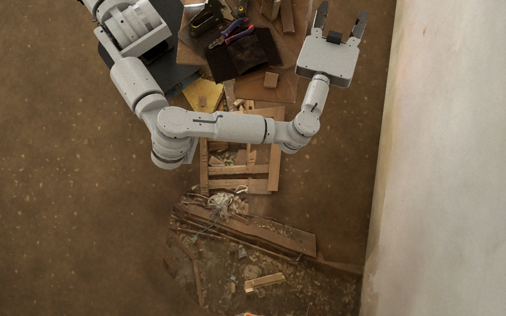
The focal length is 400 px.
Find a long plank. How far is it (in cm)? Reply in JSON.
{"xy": [264, 231], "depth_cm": 219.9}
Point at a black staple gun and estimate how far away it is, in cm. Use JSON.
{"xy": [208, 10], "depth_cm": 134.9}
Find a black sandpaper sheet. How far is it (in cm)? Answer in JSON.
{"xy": [242, 58], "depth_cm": 132.6}
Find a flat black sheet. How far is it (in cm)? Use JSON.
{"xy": [217, 65], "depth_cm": 135.5}
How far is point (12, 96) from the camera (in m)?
2.381
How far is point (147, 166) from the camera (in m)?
2.302
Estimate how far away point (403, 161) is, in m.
1.761
